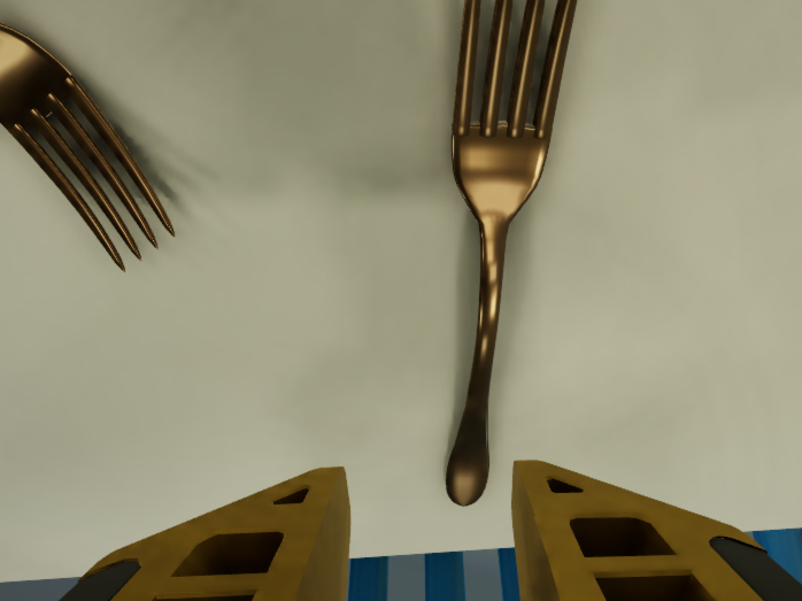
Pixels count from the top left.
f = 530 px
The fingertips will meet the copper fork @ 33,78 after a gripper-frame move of 0.099 meters to the left, 0.059 meters up and 0.079 meters forward.
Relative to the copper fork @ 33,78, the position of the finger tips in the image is lower.
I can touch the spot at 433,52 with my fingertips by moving 0.002 meters to the right, 0.065 meters up and 0.079 meters forward.
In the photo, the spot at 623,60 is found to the right of the gripper.
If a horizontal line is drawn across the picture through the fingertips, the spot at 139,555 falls below it.
